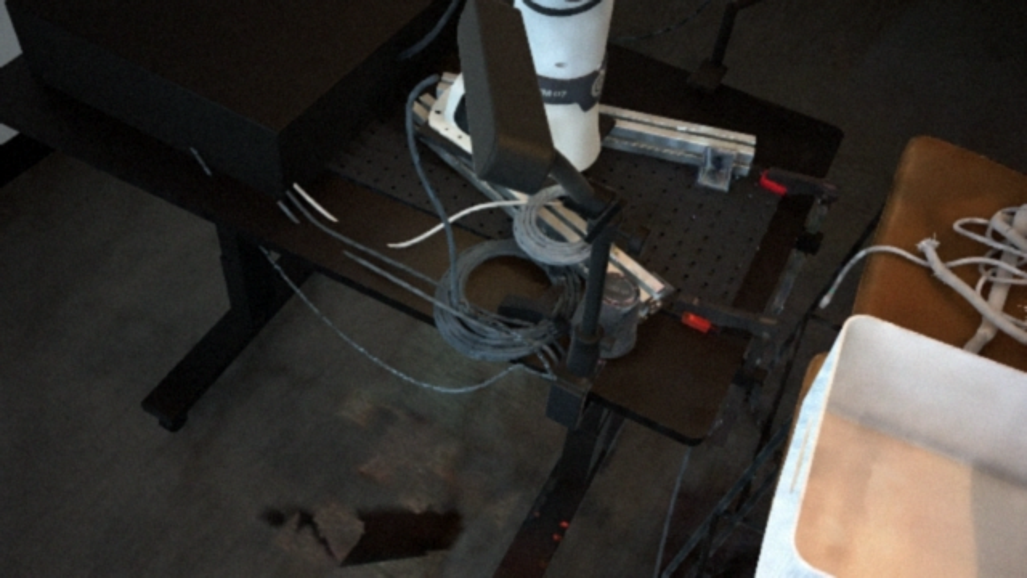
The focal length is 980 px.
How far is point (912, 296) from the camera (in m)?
1.237
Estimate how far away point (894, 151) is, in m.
2.526
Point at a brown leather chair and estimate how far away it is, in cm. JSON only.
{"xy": [807, 382], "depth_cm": 112.4}
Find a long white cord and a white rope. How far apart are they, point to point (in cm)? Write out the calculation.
Long white cord: pixel (976, 236), depth ≈ 127.1 cm
White rope: pixel (990, 315), depth ≈ 118.3 cm
Difference across the image ≈ 10.3 cm
Depth difference = 127.1 - 118.3 = 8.8 cm
Distance = sqrt(difference across the image^2 + depth difference^2) = sqrt(10.3^2 + 8.8^2) = 13.5 cm
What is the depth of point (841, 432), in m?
1.067
